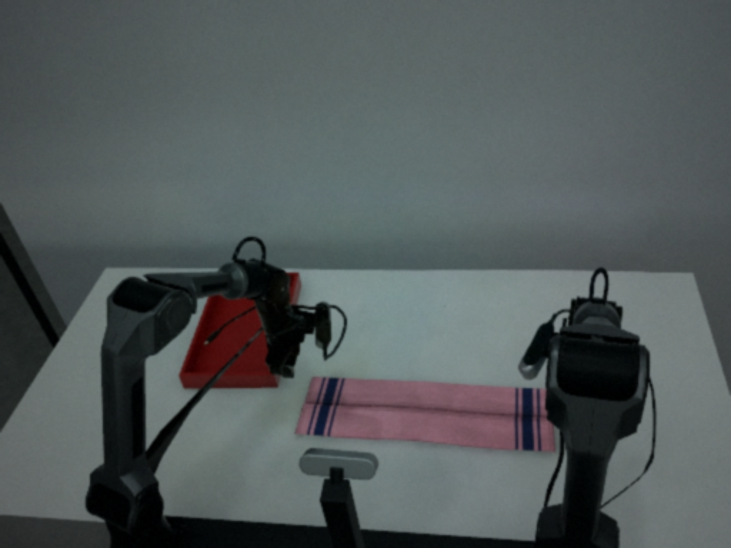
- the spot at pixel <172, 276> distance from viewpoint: 39.7 in
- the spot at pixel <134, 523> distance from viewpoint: 38.0 in
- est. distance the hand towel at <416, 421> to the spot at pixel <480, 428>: 4.6 in
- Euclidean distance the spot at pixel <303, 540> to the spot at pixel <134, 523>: 10.2 in
